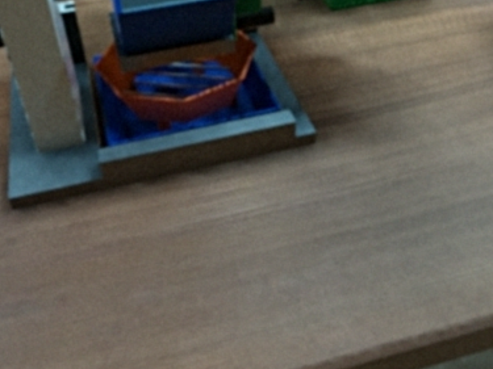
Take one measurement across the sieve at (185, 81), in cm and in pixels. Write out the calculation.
Physical span ≈ 12.1 cm
Opposite edges: (111, 88), (242, 77)
Span in the image = sqrt((242 - 111)^2 + (88 - 77)^2) = 131 px
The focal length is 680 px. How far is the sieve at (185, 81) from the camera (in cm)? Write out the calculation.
Distance = focal length * physical span / span in the image = 680 * 12.1 / 131 = 62.8 cm
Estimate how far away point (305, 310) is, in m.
0.453
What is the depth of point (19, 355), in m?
0.433
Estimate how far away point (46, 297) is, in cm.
46.9
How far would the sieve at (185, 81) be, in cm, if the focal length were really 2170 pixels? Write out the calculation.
Distance = focal length * physical span / span in the image = 2170 * 12.1 / 131 = 200.4 cm
